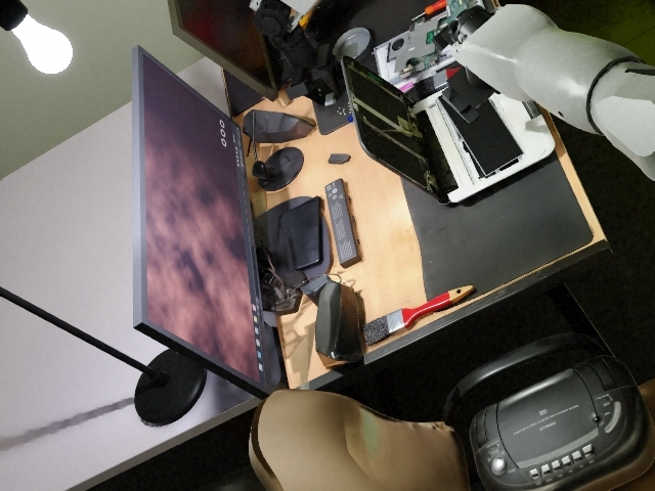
the spot at (271, 192)-the spot at (437, 193) closer to camera: the spot at (437, 193)
the desk lamp located at (186, 381) depth (from camera): 1.85 meters
line length the red handled paint brush located at (380, 328) to the desk lamp located at (186, 381): 0.42 meters
measured depth of the computer monitor located at (208, 204): 1.74 meters
closest between the spot at (550, 58) and the red handled paint brush located at (380, 328): the spot at (550, 58)
est. distance the computer monitor located at (208, 204) to the laptop shell located at (391, 125): 0.34 meters
